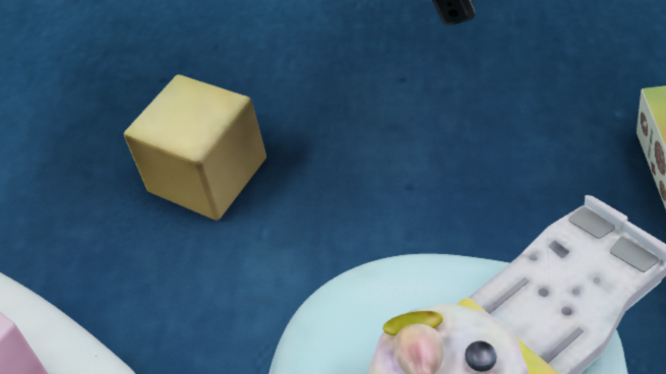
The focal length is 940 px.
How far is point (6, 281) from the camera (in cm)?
59.0
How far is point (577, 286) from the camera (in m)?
0.498
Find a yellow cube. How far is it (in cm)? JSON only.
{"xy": [187, 157], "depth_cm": 67.7}
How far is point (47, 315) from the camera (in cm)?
56.5
